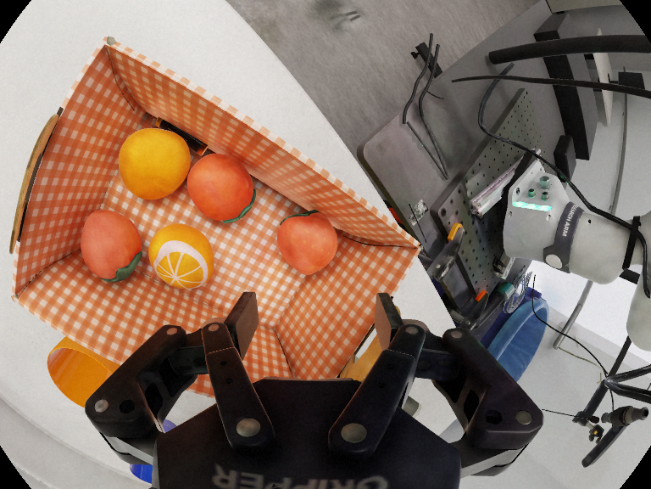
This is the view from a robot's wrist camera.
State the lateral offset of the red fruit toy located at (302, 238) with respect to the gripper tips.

The off-center distance of the red fruit toy located at (302, 238) from the gripper centerline is 1.2cm to the left.

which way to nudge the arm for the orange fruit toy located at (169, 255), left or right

The orange fruit toy located at (169, 255) lies to the gripper's left.

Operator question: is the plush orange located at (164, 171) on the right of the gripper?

Nope.

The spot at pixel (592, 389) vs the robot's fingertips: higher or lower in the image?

The spot at pixel (592, 389) is lower in the image.

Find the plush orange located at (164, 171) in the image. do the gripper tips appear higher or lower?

In the image, the gripper tips appear lower than the plush orange located at (164, 171).

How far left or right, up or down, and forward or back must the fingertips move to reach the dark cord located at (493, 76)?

The hand-frame displacement from the fingertips to the dark cord located at (493, 76) is 17.4cm to the right, 18.4cm up and 8.8cm forward.

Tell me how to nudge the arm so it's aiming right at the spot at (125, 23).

Centering the claw on the spot at (125, 23) means moving it 17.8cm to the left and 23.4cm up.

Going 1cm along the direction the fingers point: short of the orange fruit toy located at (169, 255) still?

Yep.

